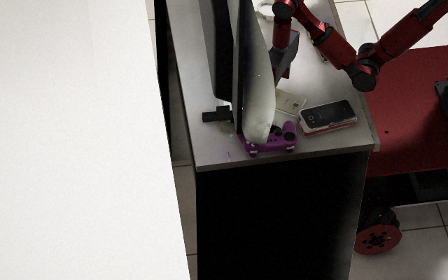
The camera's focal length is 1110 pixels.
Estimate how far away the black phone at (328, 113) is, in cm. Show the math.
True span ≈ 14.5 cm
Edges: (302, 120), (352, 108)
Apparent span = √((352 - 302)² + (120 - 108)²) = 51 px
Depth = focal length × true span / apparent span = 1110 × 14.5 / 51 = 315.6 cm
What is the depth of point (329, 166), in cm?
304.1
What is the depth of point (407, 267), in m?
3.703
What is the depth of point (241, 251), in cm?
328.2
